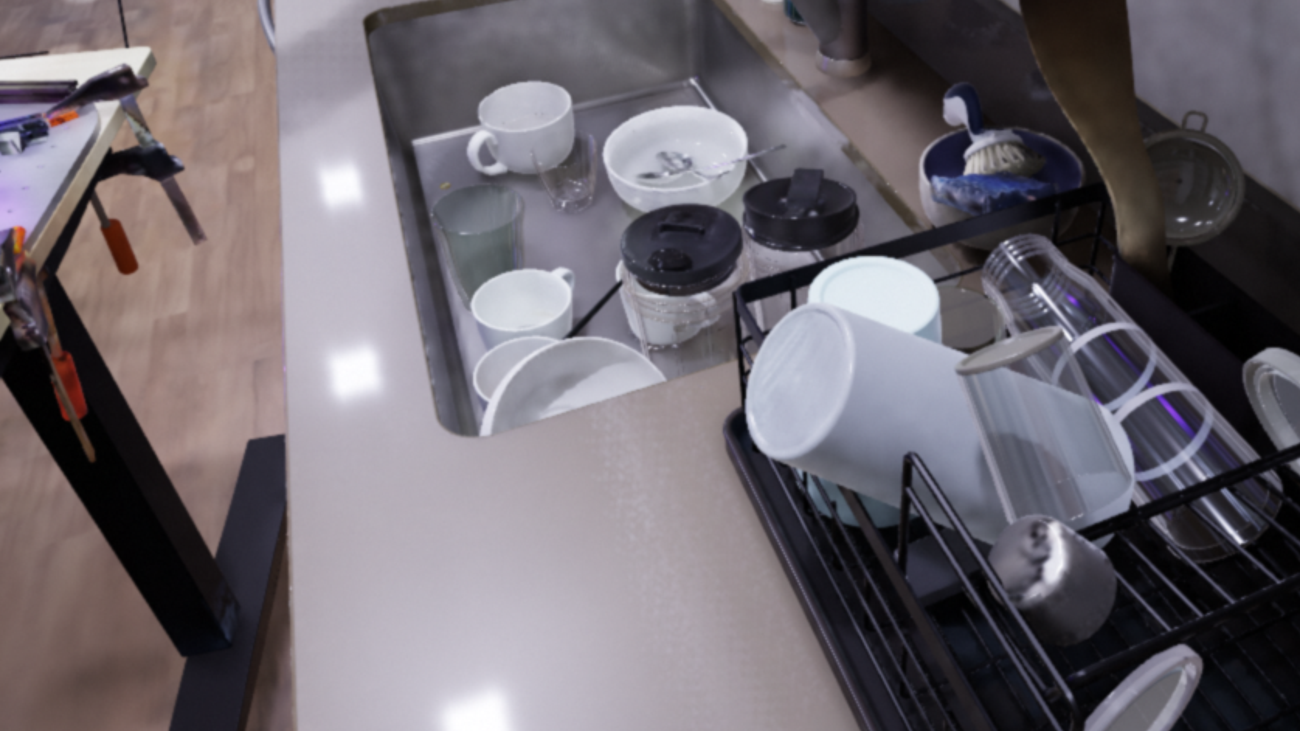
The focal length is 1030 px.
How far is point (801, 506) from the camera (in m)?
0.607
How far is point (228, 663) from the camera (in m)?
1.379
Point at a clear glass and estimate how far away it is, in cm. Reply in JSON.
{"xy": [459, 216], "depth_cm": 102.6}
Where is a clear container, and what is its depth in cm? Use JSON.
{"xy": [1051, 430], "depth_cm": 36.9}
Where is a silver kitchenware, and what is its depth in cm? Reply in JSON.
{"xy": [1049, 571], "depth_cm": 34.1}
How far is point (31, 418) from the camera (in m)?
1.106
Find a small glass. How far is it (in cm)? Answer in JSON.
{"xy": [570, 174], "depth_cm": 113.9}
